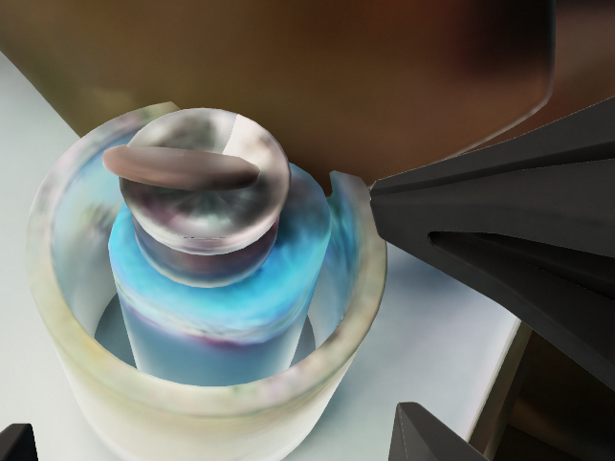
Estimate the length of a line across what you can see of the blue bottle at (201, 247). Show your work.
Real size ≈ 5.5 cm
Edge pixels: (109, 254), (329, 239)
Size in the image = √((329 - 109)² + (254 - 239)²) = 221 px
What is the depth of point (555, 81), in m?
0.266
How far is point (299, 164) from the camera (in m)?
0.204
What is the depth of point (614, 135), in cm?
13.5
